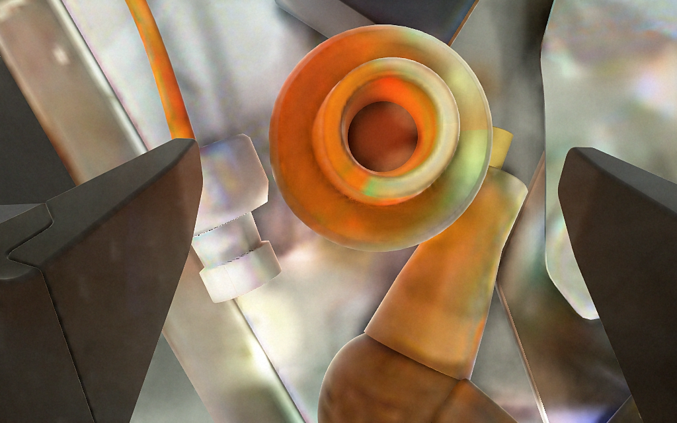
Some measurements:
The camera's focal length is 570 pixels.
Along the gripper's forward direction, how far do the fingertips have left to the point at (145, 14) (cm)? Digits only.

6.8

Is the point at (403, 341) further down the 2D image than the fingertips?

yes

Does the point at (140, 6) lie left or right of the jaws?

left

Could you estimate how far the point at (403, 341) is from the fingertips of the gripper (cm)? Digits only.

6.1

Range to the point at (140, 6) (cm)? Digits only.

16.1

